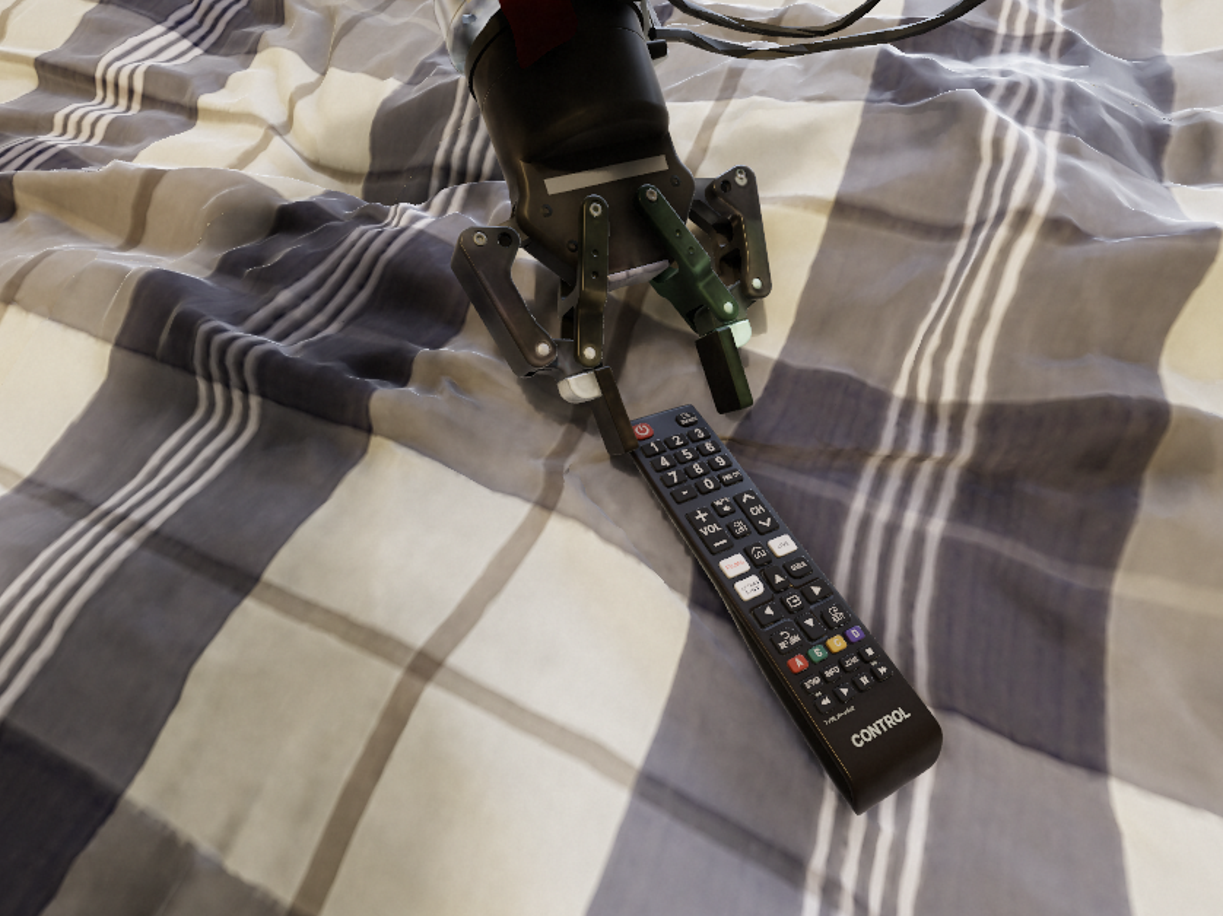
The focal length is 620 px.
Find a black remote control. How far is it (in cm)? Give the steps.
Location: (823, 639)
Opposite edges: (658, 412), (906, 783)
Apparent span = √((906 - 658)² + (783 - 412)²) = 446 px
Real span ≈ 16.6 cm
Depth = focal length · real span / apparent span = 620 · 16.6 / 446 = 23.1 cm
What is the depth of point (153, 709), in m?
0.222
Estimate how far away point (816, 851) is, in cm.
20.7
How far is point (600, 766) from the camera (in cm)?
21.0
